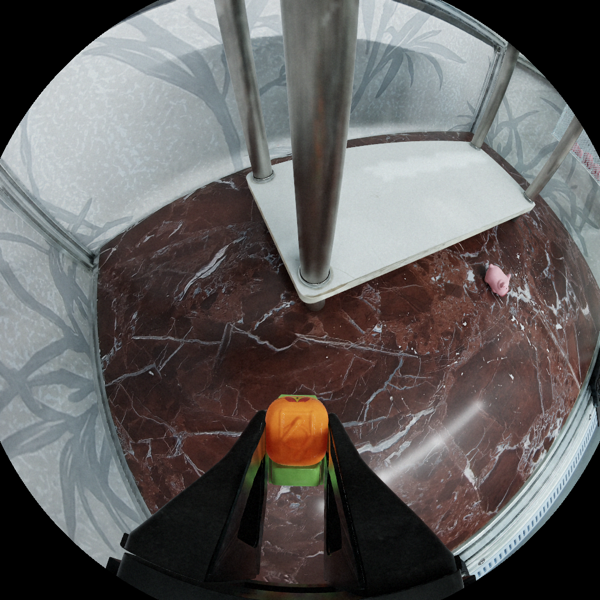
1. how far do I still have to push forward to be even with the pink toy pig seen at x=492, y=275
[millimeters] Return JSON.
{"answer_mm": 178}
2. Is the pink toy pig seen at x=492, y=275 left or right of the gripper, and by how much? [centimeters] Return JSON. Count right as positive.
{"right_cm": 26.6}
